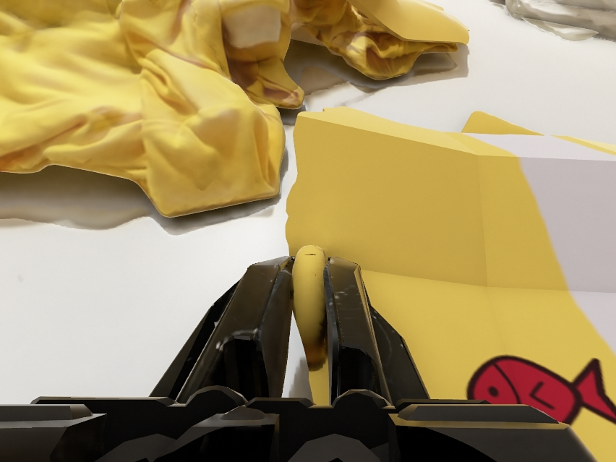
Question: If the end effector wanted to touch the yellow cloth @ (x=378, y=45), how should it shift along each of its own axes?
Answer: 47 mm to the right, 99 mm up and 185 mm forward

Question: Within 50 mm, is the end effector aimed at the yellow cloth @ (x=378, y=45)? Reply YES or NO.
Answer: NO

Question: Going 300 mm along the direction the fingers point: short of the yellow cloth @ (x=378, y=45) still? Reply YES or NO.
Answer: NO

